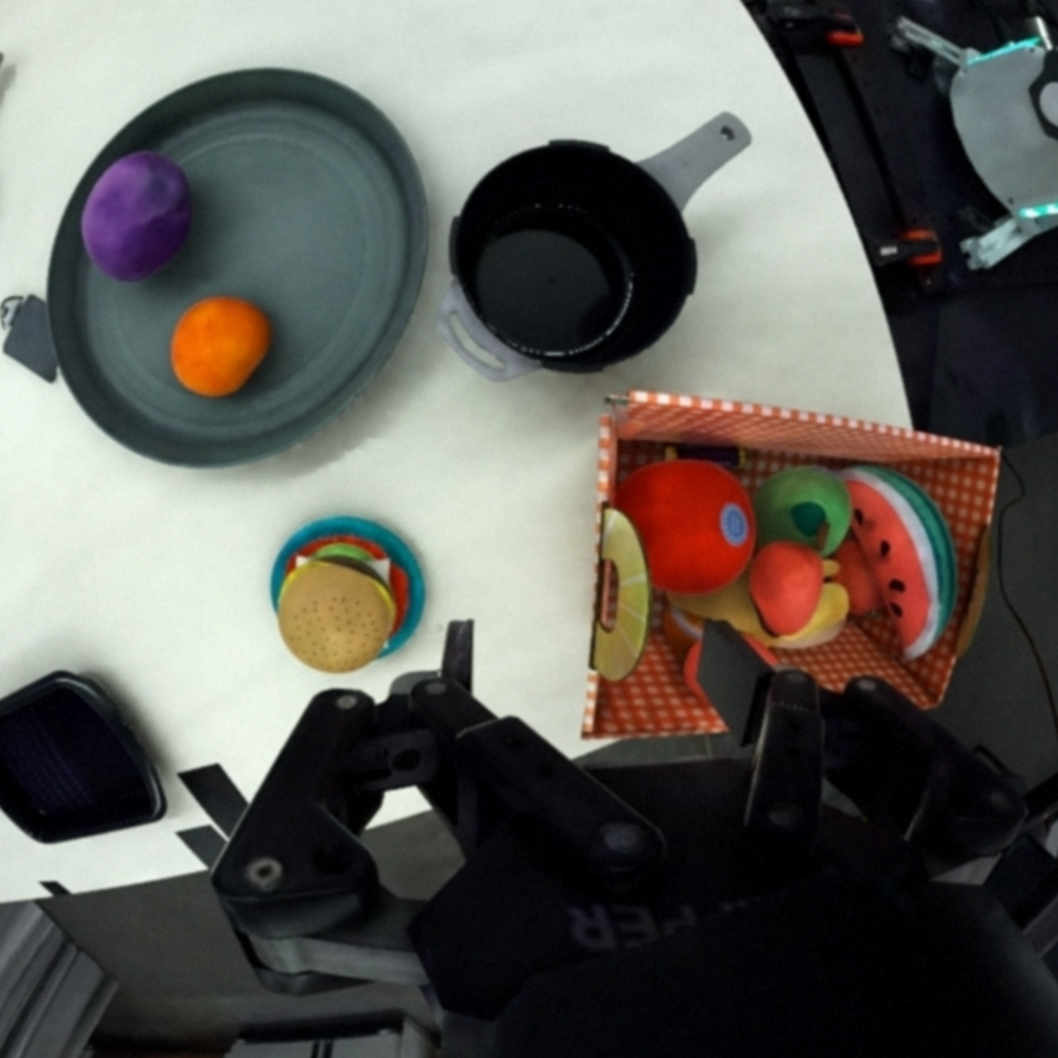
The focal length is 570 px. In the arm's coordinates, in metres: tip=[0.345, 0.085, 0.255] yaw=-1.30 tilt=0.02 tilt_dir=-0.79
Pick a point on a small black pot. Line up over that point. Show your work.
Small black pot: pixel (611, 262)
Spot straight below the gripper: (526, 507)
Gap right in the picture ≈ 0.049 m
Gap up in the picture ≈ 0.154 m
Picture right, in the arm's axes = (cos(yaw), sin(yaw)) = (cos(-1.30), sin(-1.30)) = (0.267, -0.964)
Picture up, in the arm's axes = (-sin(yaw), cos(yaw)) = (0.964, 0.267)
Move = gap right * picture right + gap up * picture up = 0.049 * (0.267, -0.964) + 0.154 * (0.964, 0.267) = (0.162, -0.006) m
Target = tip + move = (0.345, 0.085) + (0.162, -0.006) = (0.507, 0.079) m
Distance to move = sqrt(0.162^2 + (-0.006)^2) = 0.162 m
Lined up before moving (within 0.02 m)? 0.162 >= 0.02, so no
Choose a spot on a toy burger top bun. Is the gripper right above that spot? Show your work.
Toy burger top bun: pixel (322, 602)
Spot straight below the gripper: (526, 507)
Gap right in the picture ≈ -0.113 m
Gap up in the picture ≈ -0.036 m
Picture right, in the arm's axes = (cos(yaw), sin(yaw)) = (cos(-1.30), sin(-1.30)) = (0.267, -0.964)
Picture up, in the arm's axes = (-sin(yaw), cos(yaw)) = (0.964, 0.267)
Move = gap right * picture right + gap up * picture up = -0.113 * (0.267, -0.964) + (-0.036) * (0.964, 0.267) = (-0.065, 0.099) m
Target = tip + move = (0.345, 0.085) + (-0.065, 0.099) = (0.280, 0.184) m
Distance to move = sqrt((-0.065)^2 + 0.099^2) = 0.118 m
Lined up (within 0.02 m)? 0.118 >= 0.02, so no
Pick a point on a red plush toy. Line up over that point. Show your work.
Red plush toy: pixel (713, 515)
Spot straight below the gripper: (526, 507)
Gap right in the picture ≈ 0.087 m
Gap up in the picture ≈ 0.015 m
Picture right, in the arm's axes = (cos(yaw), sin(yaw)) = (cos(-1.30), sin(-1.30)) = (0.267, -0.964)
Picture up, in the arm's axes = (-sin(yaw), cos(yaw)) = (0.964, 0.267)
Move = gap right * picture right + gap up * picture up = 0.087 * (0.267, -0.964) + 0.015 * (0.964, 0.267) = (0.038, -0.080) m
Target = tip + move = (0.345, 0.085) + (0.038, -0.080) = (0.383, 0.005) m
Distance to move = sqrt(0.038^2 + (-0.080)^2) = 0.089 m
Lined up before moving (within 0.02 m)? 0.089 >= 0.02, so no
